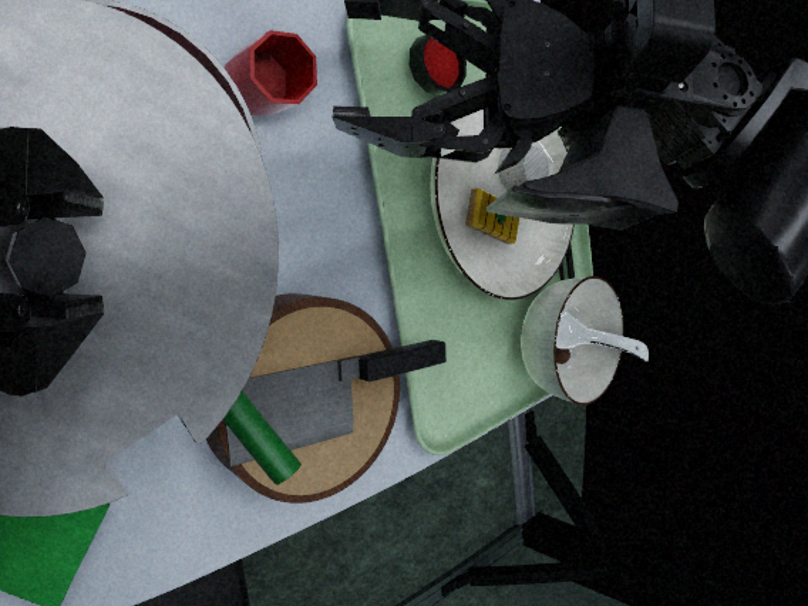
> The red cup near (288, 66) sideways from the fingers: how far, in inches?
right by 1.0 inches
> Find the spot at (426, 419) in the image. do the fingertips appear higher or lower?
higher
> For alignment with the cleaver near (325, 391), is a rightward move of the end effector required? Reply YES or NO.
YES
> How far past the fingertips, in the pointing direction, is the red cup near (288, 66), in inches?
9.2 inches
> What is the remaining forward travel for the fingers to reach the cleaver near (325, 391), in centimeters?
22.4 centimeters
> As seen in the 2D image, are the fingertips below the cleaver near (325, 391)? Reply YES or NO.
NO
